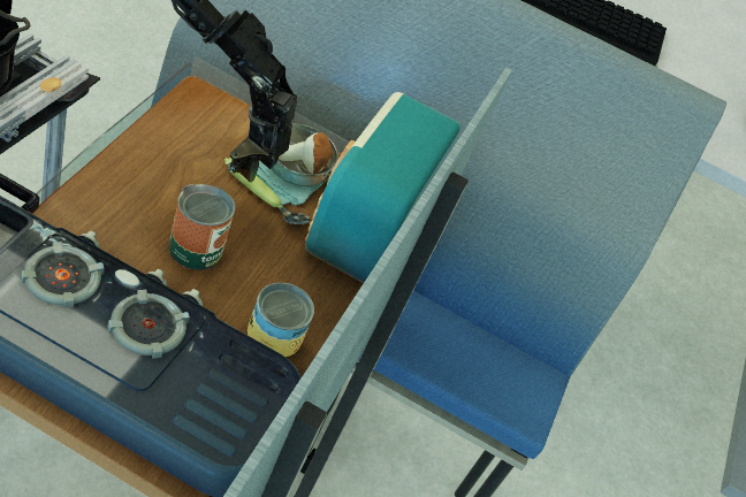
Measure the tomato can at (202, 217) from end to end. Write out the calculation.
Physical span ~ 10.3 cm
Edges: (188, 267), (212, 185)
Apparent span = sqrt((212 - 188)**2 + (267 - 185)**2) = 85 px
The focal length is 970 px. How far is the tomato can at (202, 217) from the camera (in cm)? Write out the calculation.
Depth = focal length * physical span / apparent span = 970 * 10.3 / 85 = 117.5 cm
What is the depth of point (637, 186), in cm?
140.1
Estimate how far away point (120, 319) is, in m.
1.030
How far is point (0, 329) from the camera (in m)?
0.995
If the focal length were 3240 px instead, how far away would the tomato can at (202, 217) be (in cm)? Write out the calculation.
Depth = focal length * physical span / apparent span = 3240 * 10.3 / 85 = 392.6 cm
